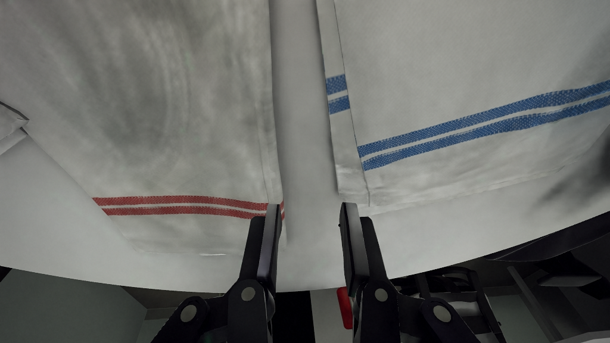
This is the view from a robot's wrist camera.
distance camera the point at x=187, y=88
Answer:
around 138 mm
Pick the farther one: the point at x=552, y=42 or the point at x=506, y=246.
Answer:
the point at x=506, y=246
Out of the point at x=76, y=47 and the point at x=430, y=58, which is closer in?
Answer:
the point at x=76, y=47
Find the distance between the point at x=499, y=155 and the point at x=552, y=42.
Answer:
around 83 mm
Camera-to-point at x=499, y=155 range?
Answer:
around 197 mm
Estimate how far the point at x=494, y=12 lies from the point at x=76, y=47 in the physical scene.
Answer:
around 205 mm
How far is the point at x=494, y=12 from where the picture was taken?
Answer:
around 128 mm
